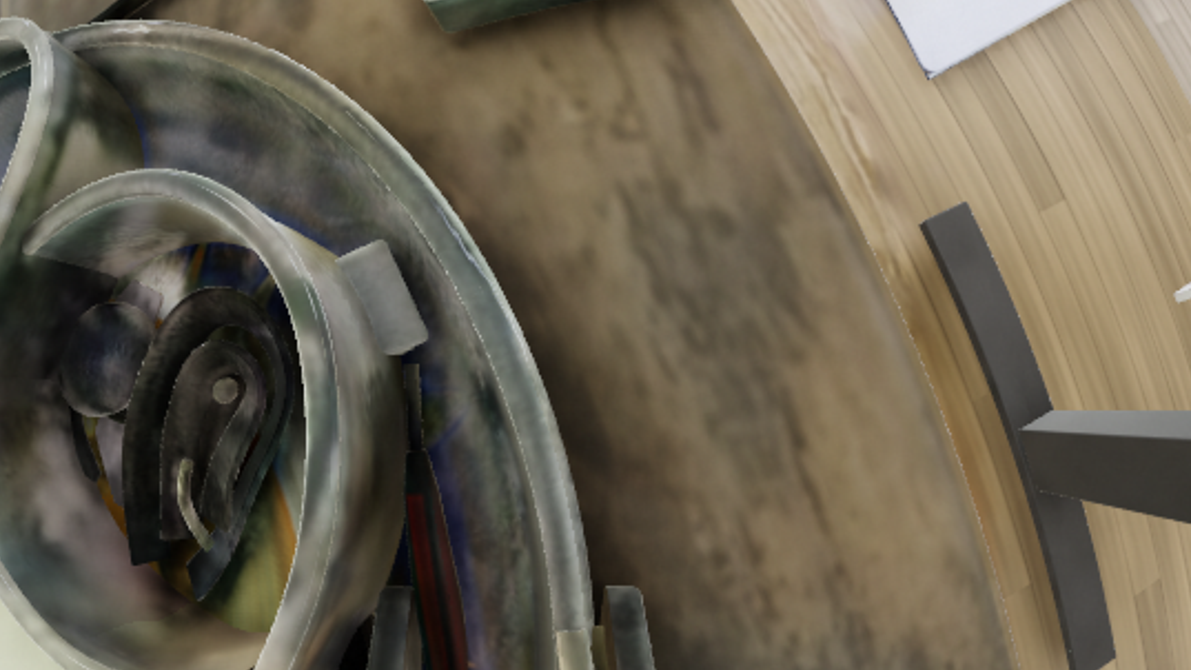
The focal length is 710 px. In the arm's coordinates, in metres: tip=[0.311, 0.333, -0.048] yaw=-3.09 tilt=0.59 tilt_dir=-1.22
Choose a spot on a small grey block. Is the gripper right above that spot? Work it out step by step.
Small grey block: at (400, 327)
Where the gripper would land: (526, 593)
Offset right in the image: about -0.017 m
Offset up in the image: about 0.055 m
Image right, in the arm's axes = (cos(yaw), sin(yaw)) = (cos(-3.09), sin(-3.09)) = (-0.999, -0.052)
Image up, in the arm's axes = (-sin(yaw), cos(yaw)) = (0.052, -0.999)
Move = offset right * image right + offset up * image up = -0.017 * (-0.999, -0.052) + 0.055 * (0.052, -0.999) = (0.020, -0.054) m
Target = tip + move = (0.311, 0.333) + (0.020, -0.054) = (0.331, 0.279) m
Length of the move = sqrt(0.020^2 + (-0.054)^2) = 0.058 m
Lined up (within 0.02 m)? 0.058 >= 0.02, so no
